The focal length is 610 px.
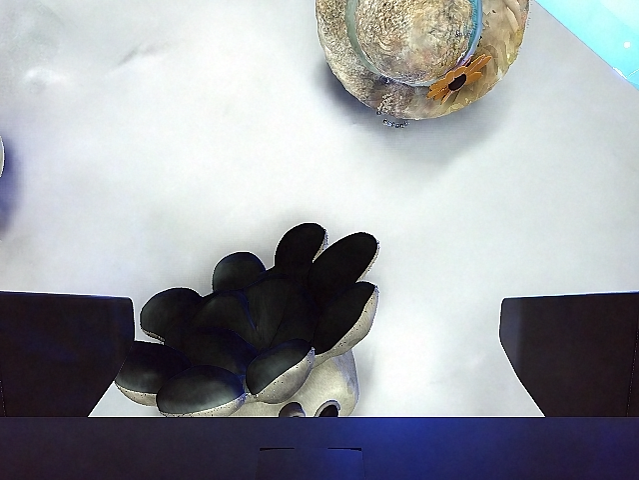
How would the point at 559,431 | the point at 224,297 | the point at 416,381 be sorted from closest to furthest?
the point at 559,431
the point at 224,297
the point at 416,381

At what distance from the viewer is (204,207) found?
0.246 metres

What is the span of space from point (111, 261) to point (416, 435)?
22.0 cm

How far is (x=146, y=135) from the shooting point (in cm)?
25.0

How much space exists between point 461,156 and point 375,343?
8.3 centimetres

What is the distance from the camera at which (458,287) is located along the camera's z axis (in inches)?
9.52

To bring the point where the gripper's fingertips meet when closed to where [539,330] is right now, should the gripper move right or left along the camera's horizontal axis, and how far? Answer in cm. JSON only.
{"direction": "right", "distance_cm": 4.4}

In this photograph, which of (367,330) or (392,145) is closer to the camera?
(367,330)

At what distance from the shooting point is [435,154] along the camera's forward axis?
0.818 ft

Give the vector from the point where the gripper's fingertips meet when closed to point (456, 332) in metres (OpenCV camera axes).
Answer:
(0.054, 0.019, 0.096)

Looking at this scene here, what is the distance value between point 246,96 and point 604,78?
0.490 ft

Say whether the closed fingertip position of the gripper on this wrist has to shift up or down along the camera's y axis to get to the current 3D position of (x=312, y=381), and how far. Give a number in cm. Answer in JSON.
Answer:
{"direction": "down", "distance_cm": 2.7}

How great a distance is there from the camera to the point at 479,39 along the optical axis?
0.211 m

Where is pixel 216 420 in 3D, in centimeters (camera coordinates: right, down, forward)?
(-0.7, 1.3, 4.4)

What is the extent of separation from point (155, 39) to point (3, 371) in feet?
0.637

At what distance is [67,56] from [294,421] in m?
0.251

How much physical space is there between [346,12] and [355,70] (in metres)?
0.021

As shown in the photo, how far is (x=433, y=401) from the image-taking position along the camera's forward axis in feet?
0.773

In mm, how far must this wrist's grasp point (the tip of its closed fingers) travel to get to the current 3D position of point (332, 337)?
38

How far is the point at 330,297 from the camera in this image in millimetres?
202

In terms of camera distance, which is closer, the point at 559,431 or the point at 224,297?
the point at 559,431

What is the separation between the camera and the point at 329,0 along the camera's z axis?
0.222 m

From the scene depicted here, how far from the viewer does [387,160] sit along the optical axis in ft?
0.817

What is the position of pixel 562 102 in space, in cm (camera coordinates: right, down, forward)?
(10.1, -5.7, 25.3)

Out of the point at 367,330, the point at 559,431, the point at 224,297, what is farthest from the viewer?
the point at 224,297

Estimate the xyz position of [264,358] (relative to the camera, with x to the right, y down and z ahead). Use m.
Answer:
(-0.015, 0.032, 0.164)

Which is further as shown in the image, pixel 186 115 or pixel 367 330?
pixel 186 115
